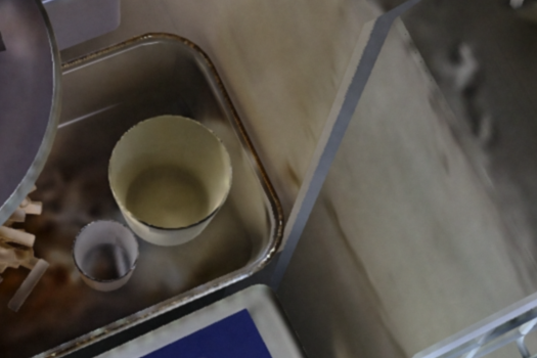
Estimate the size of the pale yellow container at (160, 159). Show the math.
True size ≈ 8.2 cm
Opposite edges: (125, 219), (213, 132)
Size in the image = √((213 - 125)² + (219 - 132)²) = 124 px
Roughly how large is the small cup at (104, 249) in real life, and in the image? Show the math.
True size ≈ 4.9 cm
Opposite edges: (91, 223), (122, 285)
Size in the image = √((122 - 91)² + (285 - 223)²) = 69 px
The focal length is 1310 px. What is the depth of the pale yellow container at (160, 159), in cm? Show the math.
Depth = focal length · true size / size in the image = 1310 · 8.2 / 124 = 86.6 cm
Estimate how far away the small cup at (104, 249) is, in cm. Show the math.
Depth = focal length · true size / size in the image = 1310 · 4.9 / 69 = 93.0 cm
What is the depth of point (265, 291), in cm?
81.6
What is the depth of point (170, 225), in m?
0.918
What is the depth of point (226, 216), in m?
0.928
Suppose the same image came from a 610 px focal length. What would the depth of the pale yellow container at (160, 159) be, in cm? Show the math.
Depth = focal length · true size / size in the image = 610 · 8.2 / 124 = 40.3 cm
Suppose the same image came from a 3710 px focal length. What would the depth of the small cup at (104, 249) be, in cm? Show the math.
Depth = focal length · true size / size in the image = 3710 · 4.9 / 69 = 263.5 cm
